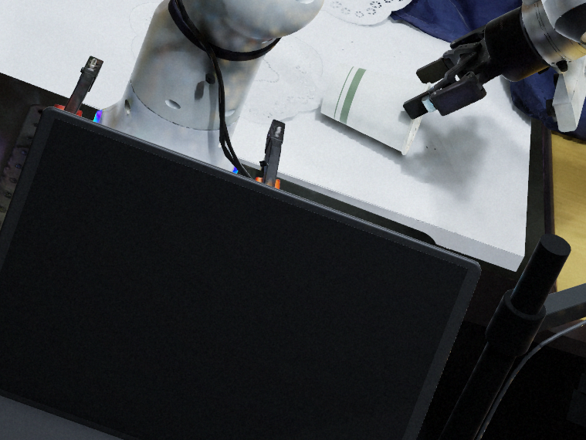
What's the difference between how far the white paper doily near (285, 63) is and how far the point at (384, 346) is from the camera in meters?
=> roughly 1.05 meters
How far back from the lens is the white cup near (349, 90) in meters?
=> roughly 3.11 meters
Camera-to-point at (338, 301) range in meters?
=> roughly 2.15 meters
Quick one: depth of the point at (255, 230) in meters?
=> roughly 2.14 meters
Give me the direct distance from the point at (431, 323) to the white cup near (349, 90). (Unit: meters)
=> roughly 0.98 meters
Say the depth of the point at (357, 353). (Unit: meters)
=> roughly 2.16 meters
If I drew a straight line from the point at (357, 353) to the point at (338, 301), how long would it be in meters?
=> roughly 0.05 meters
